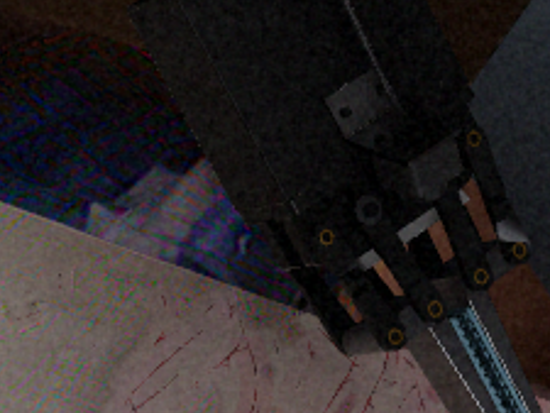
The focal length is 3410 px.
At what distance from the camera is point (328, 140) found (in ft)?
4.083

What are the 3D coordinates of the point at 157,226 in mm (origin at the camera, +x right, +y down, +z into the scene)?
(-70, 12, 2041)

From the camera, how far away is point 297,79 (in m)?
1.241

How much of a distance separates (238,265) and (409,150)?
31.61 inches

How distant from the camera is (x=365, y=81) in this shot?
1.252m

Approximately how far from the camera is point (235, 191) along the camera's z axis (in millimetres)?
1260

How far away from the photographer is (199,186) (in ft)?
6.769

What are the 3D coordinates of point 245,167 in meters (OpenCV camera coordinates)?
(-0.011, -0.014, 1.245)

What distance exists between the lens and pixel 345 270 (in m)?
1.246

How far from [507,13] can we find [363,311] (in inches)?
34.02

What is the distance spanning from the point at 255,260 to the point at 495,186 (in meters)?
0.757

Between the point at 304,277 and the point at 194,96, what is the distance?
0.082 meters

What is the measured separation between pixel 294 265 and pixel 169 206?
79.7 cm

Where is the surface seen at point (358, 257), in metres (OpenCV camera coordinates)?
(0.031, 0.019, 1.254)

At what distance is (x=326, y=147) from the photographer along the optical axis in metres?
1.244

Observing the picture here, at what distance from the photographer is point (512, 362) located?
4.206 feet

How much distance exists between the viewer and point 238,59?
123.0cm

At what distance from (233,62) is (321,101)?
1.50 inches
